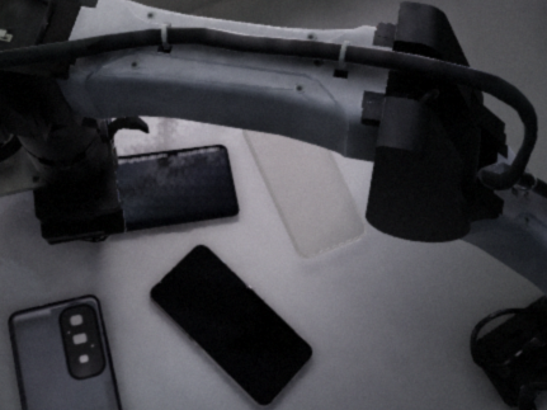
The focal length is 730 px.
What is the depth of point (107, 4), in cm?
41.2
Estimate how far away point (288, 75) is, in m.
0.388
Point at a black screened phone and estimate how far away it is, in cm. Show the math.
Location: (239, 340)
Edge pixels: (173, 266), (289, 382)
Size in pixels = √((289 - 173)² + (382 - 266)²) = 164 px
True size ≈ 14.6 cm
Distance from the camera = focal length · true size / size in pixels = 730 · 14.6 / 164 = 65.0 cm
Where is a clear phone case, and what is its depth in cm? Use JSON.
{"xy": [307, 222], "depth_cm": 70.6}
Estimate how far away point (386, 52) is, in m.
0.374
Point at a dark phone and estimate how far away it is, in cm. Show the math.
Location: (178, 173)
Edge pixels: (171, 149), (182, 224)
Size in pixels = √((182 - 171)² + (224 - 149)²) = 76 px
True size ≈ 7.5 cm
Distance from the camera = focal length · true size / size in pixels = 730 · 7.5 / 76 = 72.0 cm
